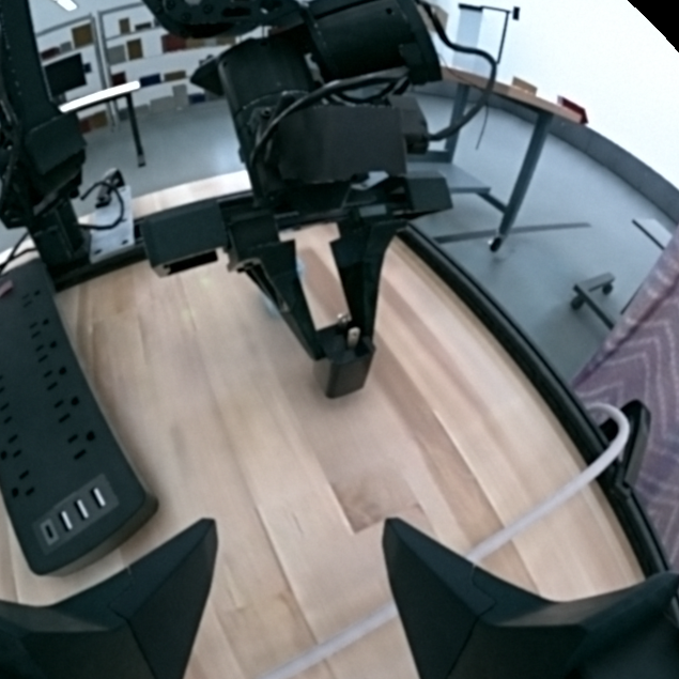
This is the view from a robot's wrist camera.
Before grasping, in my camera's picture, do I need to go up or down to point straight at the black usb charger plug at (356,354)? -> Up
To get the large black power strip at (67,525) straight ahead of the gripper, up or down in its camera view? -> Down
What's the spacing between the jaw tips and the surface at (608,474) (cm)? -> About 25.8 centimeters
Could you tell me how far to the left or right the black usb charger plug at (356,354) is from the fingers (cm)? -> Right 3.4 centimeters
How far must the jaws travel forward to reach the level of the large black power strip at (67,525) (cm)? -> About 5.7 centimeters
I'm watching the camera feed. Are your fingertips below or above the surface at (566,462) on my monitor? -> Below
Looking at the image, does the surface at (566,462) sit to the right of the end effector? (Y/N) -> Y
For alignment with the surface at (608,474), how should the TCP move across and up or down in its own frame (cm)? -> Right 24.1 centimeters and down 4.2 centimeters
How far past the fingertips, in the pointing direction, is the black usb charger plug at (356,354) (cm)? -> About 11.1 centimeters
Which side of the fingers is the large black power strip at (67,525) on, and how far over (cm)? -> Left 13.5 centimeters
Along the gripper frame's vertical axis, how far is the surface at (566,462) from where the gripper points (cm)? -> Down 3.9 centimeters
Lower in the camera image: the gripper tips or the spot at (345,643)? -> The spot at (345,643)
